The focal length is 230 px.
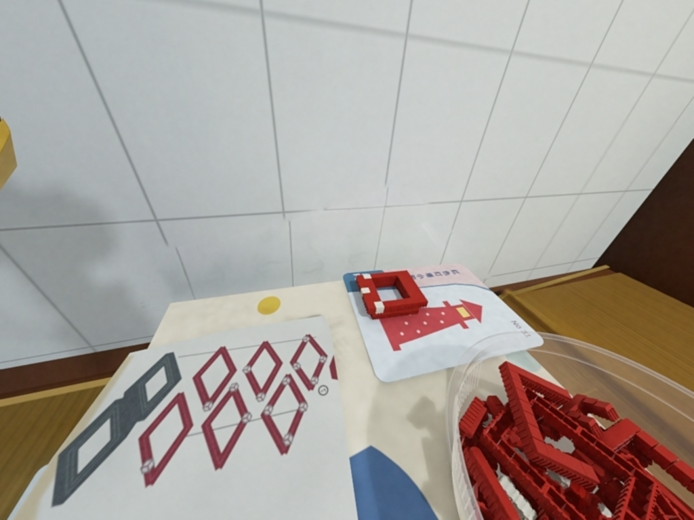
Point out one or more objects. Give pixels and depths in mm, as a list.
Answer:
- red bar (488, 481): 117 mm

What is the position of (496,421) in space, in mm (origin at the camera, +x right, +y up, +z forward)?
(90, -97, 138)

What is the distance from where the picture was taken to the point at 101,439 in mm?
151

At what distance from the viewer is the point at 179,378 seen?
18.6cm

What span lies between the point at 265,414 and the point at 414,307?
0.168 meters

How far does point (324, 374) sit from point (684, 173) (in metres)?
1.194

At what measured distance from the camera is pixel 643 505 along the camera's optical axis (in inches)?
4.34

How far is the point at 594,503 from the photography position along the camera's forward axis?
0.394 feet

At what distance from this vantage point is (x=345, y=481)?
0.140m

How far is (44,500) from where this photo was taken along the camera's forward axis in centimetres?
12.7

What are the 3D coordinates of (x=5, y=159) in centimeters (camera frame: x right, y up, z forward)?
(-14.7, 4.3, 9.9)

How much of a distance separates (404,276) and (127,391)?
275 mm

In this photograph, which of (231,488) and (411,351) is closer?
(231,488)

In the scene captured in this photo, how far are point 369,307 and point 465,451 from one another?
0.131m

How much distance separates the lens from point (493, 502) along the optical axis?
111 mm

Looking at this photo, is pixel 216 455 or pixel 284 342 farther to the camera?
pixel 284 342

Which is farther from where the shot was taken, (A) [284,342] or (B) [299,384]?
(A) [284,342]

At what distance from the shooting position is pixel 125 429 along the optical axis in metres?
0.156
